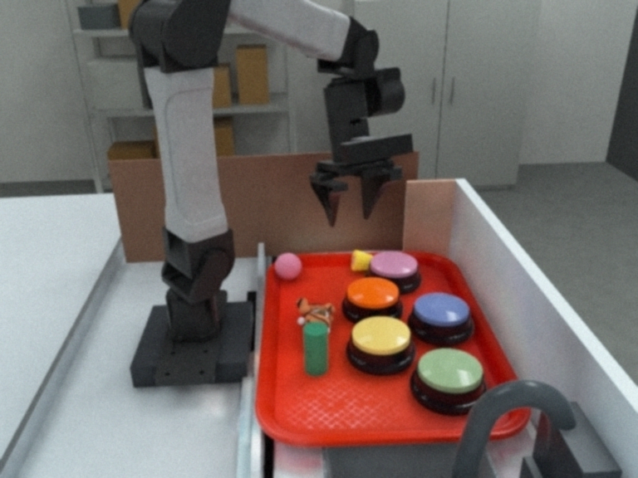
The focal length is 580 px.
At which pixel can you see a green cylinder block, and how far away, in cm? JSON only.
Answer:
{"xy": [317, 336], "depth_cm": 66.2}

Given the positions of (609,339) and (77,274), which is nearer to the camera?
(77,274)

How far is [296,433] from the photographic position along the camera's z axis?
0.60 metres

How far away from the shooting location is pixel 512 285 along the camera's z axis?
68.8cm

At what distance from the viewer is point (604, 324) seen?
2.13 m

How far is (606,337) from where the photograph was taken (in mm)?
2061

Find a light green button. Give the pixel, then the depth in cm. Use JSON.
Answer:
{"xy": [448, 392], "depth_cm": 62.0}

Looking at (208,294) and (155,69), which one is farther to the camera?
(208,294)

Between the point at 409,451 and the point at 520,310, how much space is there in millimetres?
205

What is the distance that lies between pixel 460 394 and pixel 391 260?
28.5cm

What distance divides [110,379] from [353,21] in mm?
543

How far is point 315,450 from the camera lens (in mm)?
617

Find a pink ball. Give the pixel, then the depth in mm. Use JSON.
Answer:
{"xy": [285, 267], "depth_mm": 874}

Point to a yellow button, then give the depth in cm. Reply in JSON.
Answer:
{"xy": [389, 357], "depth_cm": 67.8}

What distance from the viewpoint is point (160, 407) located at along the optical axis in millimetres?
681

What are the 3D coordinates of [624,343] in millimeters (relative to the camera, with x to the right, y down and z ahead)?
(1069, 368, 2024)

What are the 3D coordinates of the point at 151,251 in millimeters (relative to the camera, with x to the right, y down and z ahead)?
(-290, 22, 1001)

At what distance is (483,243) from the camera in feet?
2.58

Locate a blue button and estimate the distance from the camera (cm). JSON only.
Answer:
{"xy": [433, 317], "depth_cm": 73.5}

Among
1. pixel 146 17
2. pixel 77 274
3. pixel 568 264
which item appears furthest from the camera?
pixel 568 264

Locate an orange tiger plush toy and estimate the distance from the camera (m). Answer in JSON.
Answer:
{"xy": [328, 309], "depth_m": 0.776}

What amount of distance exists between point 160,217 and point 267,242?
0.610 ft

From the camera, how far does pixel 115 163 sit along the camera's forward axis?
3.047 ft
